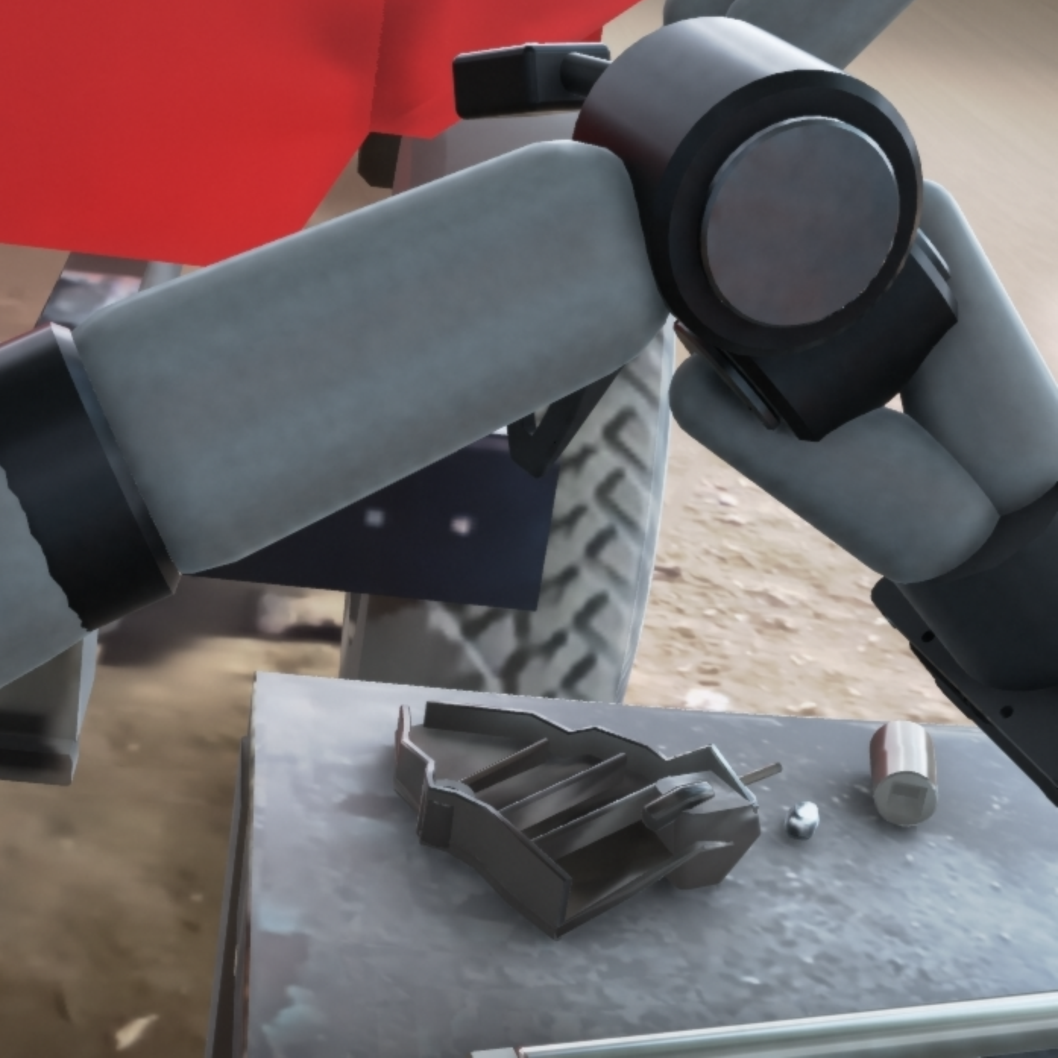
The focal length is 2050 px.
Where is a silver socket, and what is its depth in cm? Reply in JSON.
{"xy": [899, 784], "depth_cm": 72.4}
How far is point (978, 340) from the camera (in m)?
0.490
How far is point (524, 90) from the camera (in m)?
0.697
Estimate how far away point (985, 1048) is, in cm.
59.0
